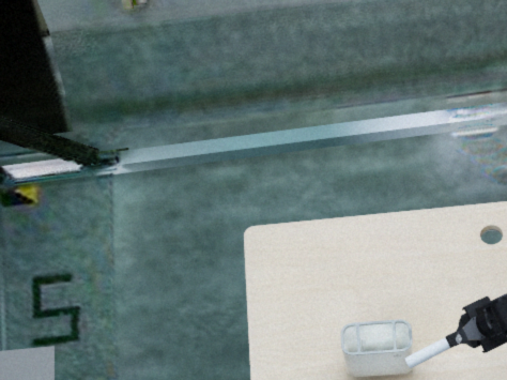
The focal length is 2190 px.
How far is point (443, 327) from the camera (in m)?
4.751
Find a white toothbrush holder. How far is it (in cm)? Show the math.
Position in the image: (363, 354)
Endpoints: (342, 350), (412, 345)
Apparent size = sqrt((412 - 342)**2 + (350 - 345)**2) = 70 px
Physical size ~ 14.9 cm
Distance from the camera = focal length * physical size / apparent size = 2190 * 14.9 / 70 = 466.2 cm
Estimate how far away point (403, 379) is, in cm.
469.9
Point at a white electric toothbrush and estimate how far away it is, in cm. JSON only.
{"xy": [429, 349], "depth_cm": 449.9}
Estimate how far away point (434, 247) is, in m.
4.847
